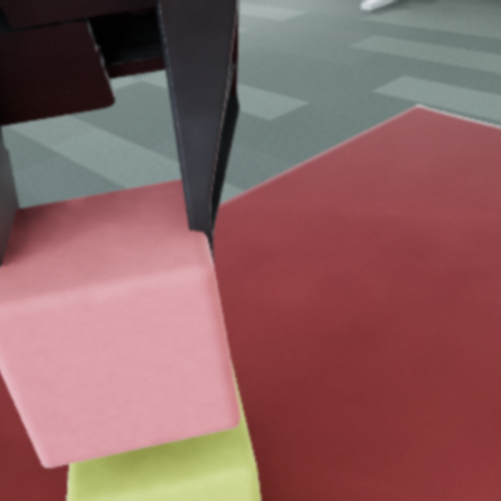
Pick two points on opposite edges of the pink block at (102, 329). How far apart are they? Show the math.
Actual size ≈ 8.0 cm
Opposite edges: (76, 198), (127, 450)
Size in pixels = √((127 - 76)² + (450 - 198)²) = 257 px
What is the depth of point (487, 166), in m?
0.482
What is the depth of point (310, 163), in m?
0.515
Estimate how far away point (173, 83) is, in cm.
15.5
